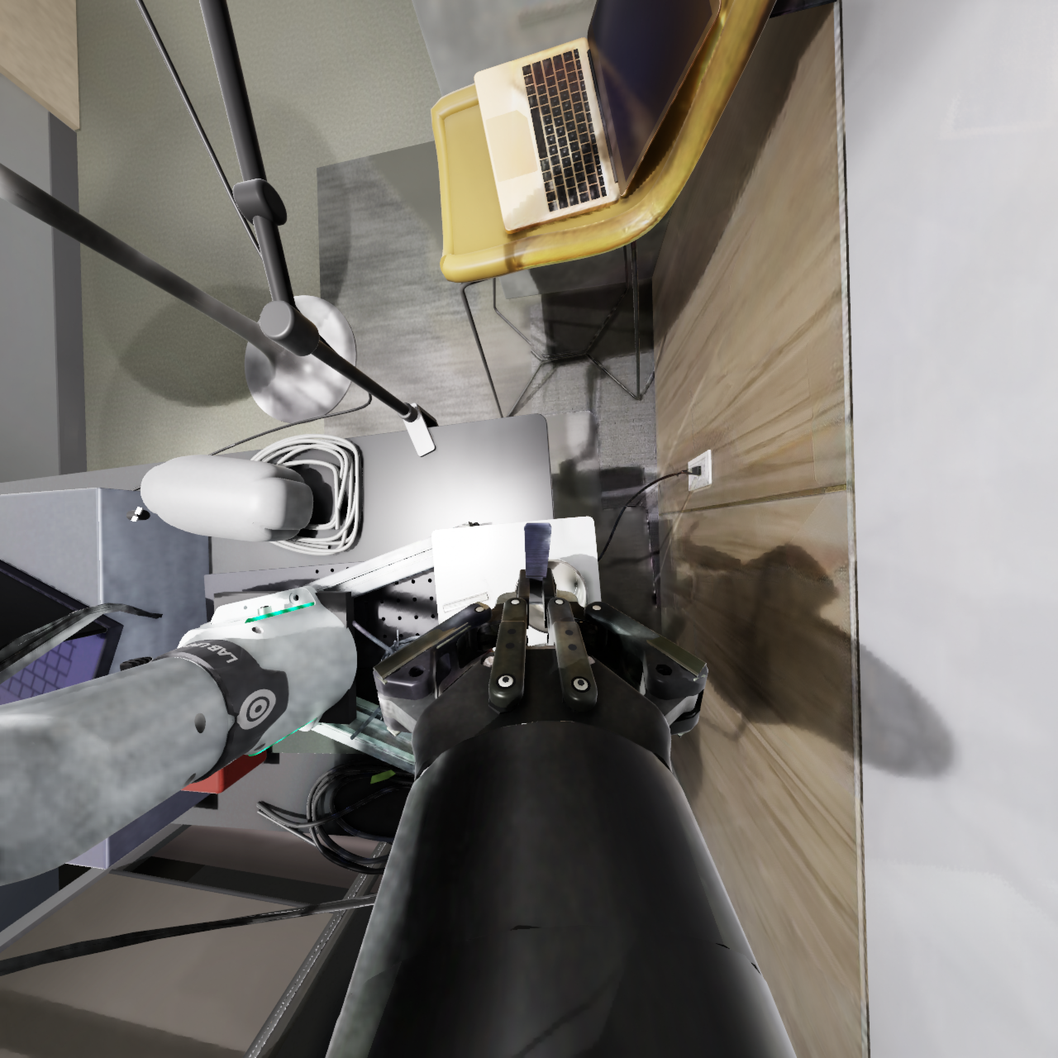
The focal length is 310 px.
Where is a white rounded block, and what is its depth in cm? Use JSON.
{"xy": [228, 488], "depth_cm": 38.8}
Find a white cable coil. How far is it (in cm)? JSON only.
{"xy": [286, 446], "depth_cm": 48.3}
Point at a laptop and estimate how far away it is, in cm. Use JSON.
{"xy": [571, 113], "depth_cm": 55.9}
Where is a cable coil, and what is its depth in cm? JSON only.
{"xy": [347, 860], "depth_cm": 46.4}
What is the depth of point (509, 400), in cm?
134.8
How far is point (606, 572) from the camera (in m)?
1.290
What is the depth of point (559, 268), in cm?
118.9
